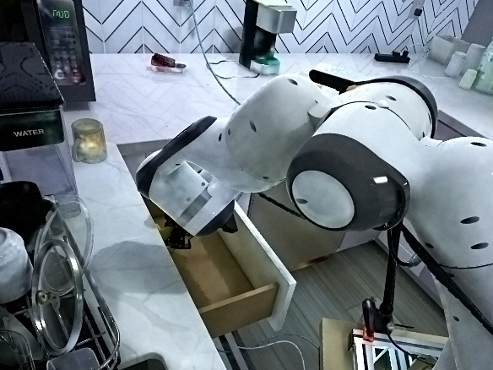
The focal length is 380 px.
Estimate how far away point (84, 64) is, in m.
1.05
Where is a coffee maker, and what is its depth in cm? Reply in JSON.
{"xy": [257, 35], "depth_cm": 152.7}
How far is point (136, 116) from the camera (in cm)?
115.5
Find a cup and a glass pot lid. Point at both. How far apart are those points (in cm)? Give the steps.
Cup: pixel (2, 260), depth ≈ 51.2 cm
Glass pot lid: pixel (62, 329), depth ≈ 49.1 cm
Difference across the image ≈ 12.9 cm
Depth difference = 51.2 − 49.1 = 2.1 cm
Distance = √(difference across the image² + depth difference²) = √(12.9² + 2.1²) = 13.1 cm
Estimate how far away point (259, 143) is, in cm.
43.3
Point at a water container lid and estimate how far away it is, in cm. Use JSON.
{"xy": [8, 75], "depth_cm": 65.3}
